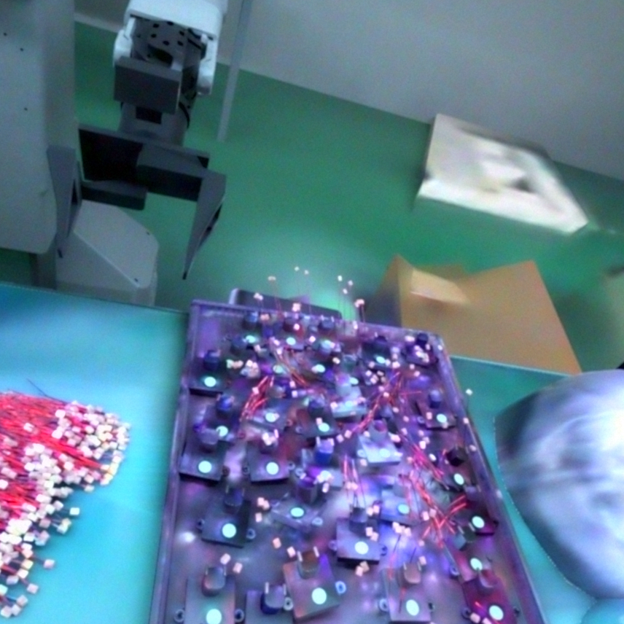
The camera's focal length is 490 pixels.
[request] What is the distance between the camera and the module at [204, 378] in mm?
[reply] 479 mm
[request] I need to know if the surface at [463, 618] is closer than 300 mm to the camera. Yes or no?
[reply] no
[request] What is the distance between the module at [204, 378] and the surface at [73, 616], measured point to point in mm?
[reply] 209 mm
[request] For this photo, is the surface at [338, 533] or the surface at [219, 332] closer to the camera?
[reply] the surface at [338, 533]
